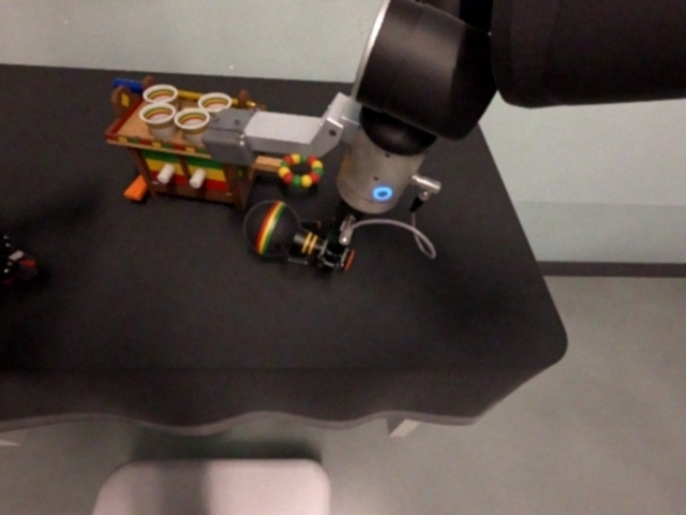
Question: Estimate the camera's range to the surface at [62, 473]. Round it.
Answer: 94cm or so.

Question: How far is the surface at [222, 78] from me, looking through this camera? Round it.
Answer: The surface at [222, 78] sits about 73cm away.

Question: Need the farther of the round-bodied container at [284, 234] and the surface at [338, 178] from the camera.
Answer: The round-bodied container at [284, 234].

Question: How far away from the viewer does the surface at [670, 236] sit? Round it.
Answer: About 127cm.

